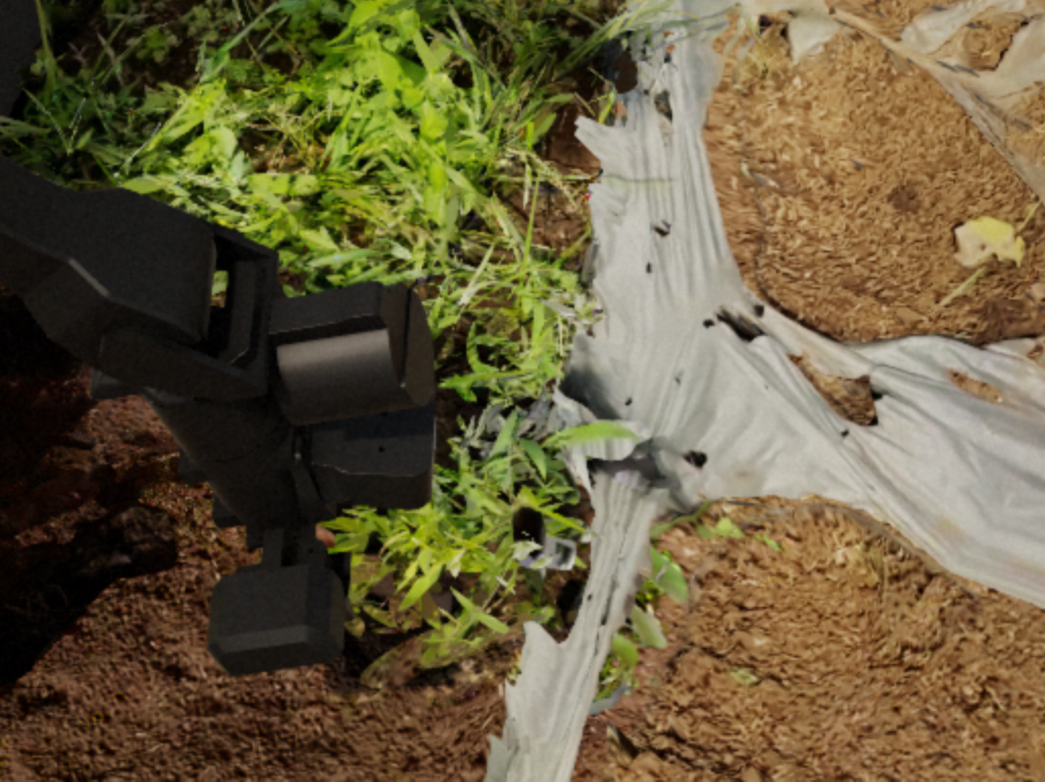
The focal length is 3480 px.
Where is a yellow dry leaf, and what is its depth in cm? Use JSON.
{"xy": [1003, 247], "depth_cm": 187.4}
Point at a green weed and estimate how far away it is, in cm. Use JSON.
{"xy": [506, 469], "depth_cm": 177.8}
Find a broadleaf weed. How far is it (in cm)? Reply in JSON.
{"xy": [390, 668], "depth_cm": 174.6}
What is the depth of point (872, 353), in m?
1.835
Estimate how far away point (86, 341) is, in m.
1.526
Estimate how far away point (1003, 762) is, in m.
1.715
